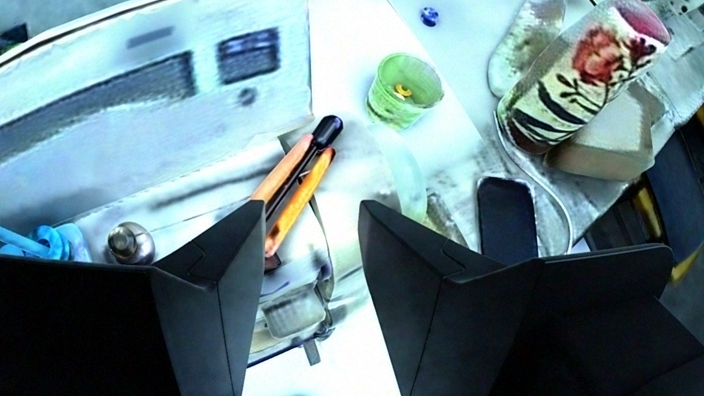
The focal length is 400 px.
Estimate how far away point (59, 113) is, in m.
0.147
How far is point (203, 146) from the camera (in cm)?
18.9
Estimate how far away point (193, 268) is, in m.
0.063
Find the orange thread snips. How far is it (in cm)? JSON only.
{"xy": [290, 161], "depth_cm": 20.2}
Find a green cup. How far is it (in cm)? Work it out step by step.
Pixel: (392, 70)
Edges: (374, 79), (436, 105)
Apparent size = √((436 - 374)² + (105 - 79)²) = 67 px
True size ≈ 7.7 cm
Distance = focal length · true size / apparent size = 400 · 7.7 / 67 = 46.0 cm
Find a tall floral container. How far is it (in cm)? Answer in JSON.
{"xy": [602, 53], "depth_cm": 30.5}
